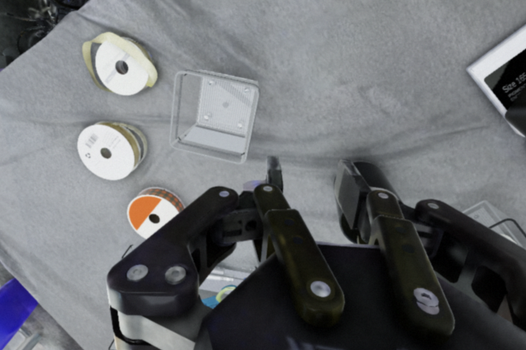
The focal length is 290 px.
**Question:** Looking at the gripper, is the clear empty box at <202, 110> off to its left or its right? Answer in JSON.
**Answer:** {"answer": "left"}

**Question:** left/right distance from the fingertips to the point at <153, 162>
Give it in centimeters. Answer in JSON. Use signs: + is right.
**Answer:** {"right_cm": -21.3}

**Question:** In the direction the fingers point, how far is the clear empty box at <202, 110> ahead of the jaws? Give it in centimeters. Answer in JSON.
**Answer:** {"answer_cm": 25.5}

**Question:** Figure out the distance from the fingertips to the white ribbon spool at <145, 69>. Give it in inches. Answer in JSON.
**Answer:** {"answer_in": 13.1}

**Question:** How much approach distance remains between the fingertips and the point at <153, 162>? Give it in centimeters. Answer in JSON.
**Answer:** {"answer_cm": 29.3}

